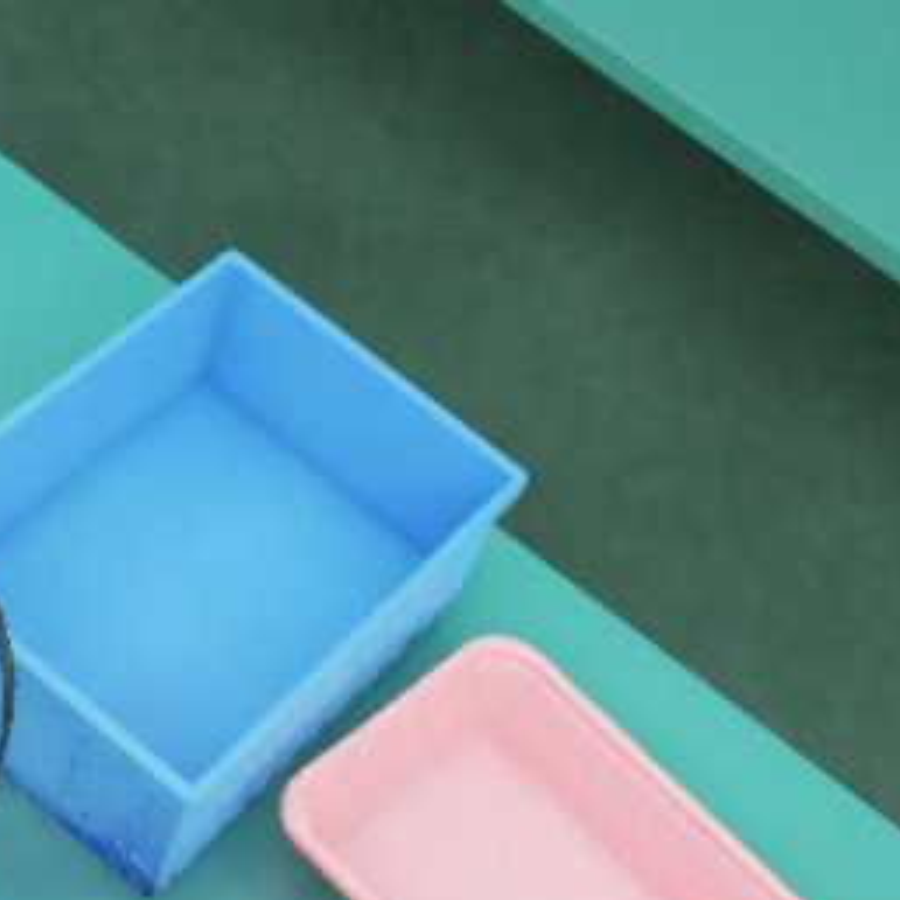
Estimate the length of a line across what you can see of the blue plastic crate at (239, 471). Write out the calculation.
Physical span ≈ 27.3 cm
Opposite edges: (36, 392), (346, 706)
Span in pixels = √((346 − 36)² + (706 − 392)²) = 441 px
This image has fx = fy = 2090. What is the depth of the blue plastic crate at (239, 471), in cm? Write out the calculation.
Depth = focal length × physical span / span in pixels = 2090 × 27.3 / 441 = 129.4 cm
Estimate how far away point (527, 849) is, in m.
1.310
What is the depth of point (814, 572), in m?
2.455
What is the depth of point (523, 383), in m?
2.515
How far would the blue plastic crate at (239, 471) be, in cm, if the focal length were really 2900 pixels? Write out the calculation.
Depth = focal length × physical span / span in pixels = 2900 × 27.3 / 441 = 179.5 cm
